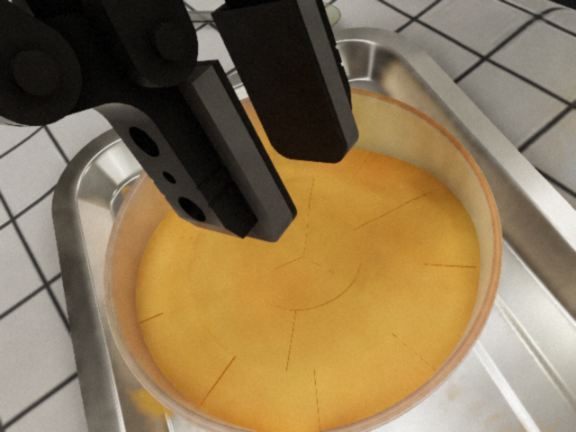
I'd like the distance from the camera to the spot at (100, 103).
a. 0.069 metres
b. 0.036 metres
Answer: a
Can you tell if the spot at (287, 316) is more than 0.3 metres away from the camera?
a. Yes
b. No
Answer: b
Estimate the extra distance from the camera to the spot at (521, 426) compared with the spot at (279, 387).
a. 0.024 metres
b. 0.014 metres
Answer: a
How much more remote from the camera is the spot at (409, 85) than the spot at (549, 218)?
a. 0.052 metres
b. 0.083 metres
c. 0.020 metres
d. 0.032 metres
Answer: a
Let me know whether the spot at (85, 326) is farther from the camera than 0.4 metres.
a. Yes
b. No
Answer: b
